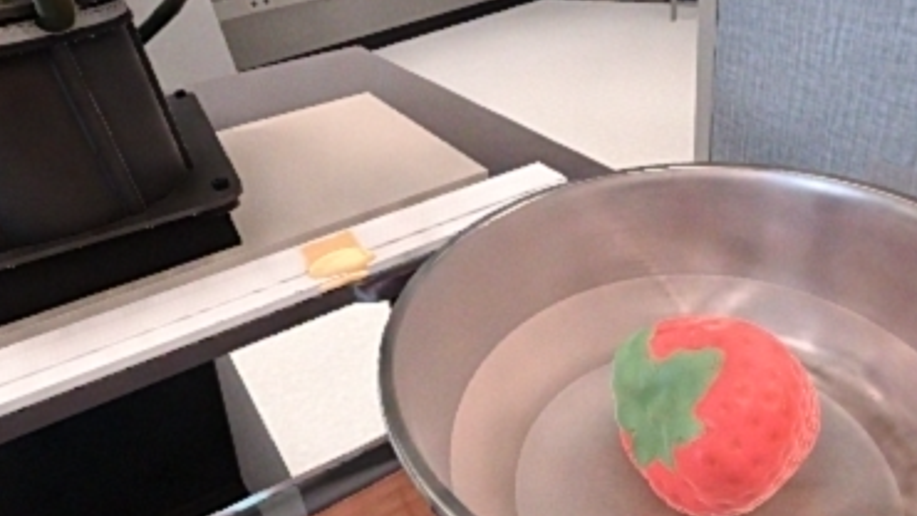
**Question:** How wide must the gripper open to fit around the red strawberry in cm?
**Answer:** approx. 3.7 cm

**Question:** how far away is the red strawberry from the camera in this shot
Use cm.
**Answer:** approx. 11.5 cm

